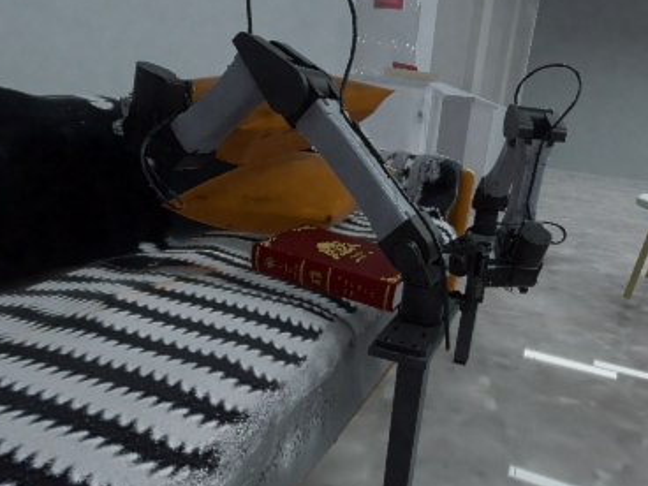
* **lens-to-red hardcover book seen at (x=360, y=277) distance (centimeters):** 73.6
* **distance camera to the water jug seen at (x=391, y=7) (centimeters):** 187.1
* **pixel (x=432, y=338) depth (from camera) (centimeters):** 57.6
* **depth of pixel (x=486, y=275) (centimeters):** 80.6
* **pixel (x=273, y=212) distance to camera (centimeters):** 99.7
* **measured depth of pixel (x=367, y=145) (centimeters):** 62.3
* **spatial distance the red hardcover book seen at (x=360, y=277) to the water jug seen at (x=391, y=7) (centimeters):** 151.0
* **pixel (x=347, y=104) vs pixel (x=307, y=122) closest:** pixel (x=307, y=122)
